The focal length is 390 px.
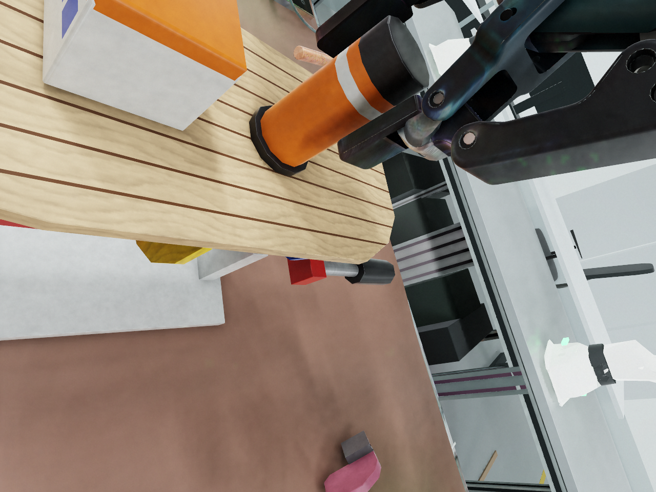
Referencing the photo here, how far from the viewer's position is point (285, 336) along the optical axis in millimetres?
432

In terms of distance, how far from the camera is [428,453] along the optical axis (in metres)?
0.573

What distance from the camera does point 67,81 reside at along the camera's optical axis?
0.387ft

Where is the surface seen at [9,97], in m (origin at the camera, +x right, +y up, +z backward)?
(-0.091, 0.042, -0.111)

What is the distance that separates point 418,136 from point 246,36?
5.02 inches

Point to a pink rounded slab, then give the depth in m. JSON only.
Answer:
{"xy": [368, 466], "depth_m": 0.400}

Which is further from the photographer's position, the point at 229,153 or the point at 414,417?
the point at 414,417

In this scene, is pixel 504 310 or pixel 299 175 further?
pixel 504 310

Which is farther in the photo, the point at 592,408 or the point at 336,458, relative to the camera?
the point at 592,408

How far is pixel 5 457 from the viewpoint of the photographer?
0.234 m

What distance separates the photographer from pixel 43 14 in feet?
0.416

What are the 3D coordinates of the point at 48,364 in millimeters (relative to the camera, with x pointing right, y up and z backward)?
(-189, -80, -264)

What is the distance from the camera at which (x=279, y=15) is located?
640 millimetres

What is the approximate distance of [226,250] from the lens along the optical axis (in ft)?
1.098

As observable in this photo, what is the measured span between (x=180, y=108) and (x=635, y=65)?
0.137 metres

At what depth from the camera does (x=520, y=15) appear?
110 mm

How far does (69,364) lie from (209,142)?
212 millimetres

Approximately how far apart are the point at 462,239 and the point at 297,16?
3.081ft
